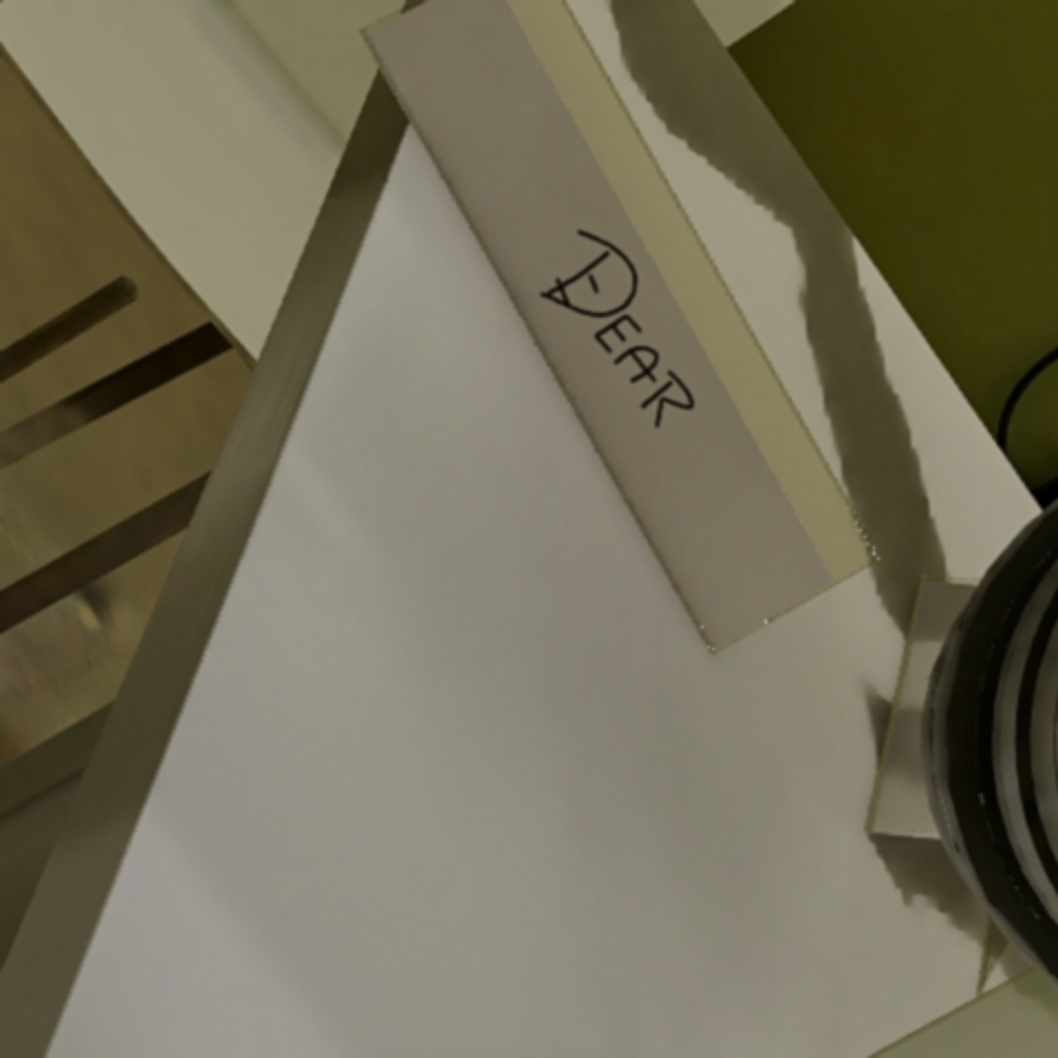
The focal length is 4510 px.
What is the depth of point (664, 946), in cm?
110.1
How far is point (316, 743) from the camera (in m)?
0.98
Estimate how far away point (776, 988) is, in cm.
115.6
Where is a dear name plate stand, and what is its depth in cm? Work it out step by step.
Location: (585, 239)
Edge pixels: (534, 343), (705, 247)
Size in pixels = sqrt((705 - 534)**2 + (343 - 247)**2) = 196 px
Actual size ~ 5.6 cm
Distance from the camera = focal length * actual size / size in pixels = 4510 * 5.6 / 196 = 128.9 cm
